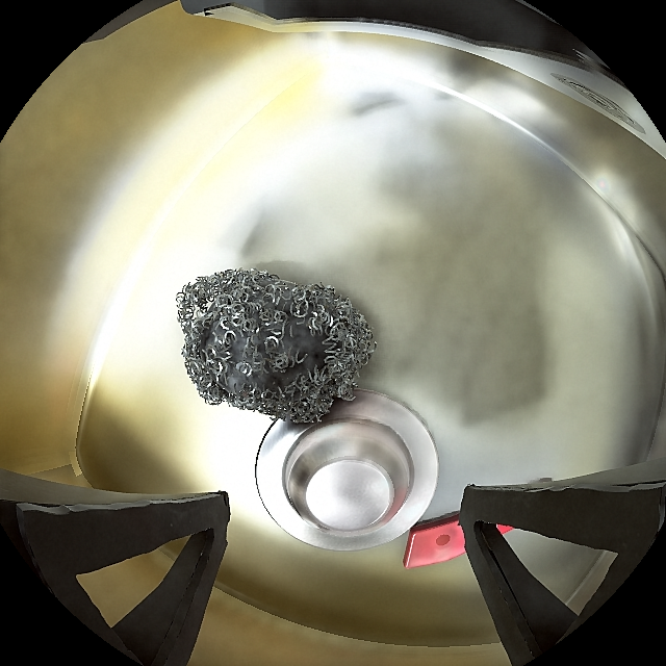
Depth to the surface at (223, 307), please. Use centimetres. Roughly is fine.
about 8 cm
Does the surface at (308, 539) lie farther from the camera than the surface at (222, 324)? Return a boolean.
true
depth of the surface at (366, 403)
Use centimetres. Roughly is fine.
about 11 cm
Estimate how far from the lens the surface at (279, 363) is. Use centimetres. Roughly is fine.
about 8 cm
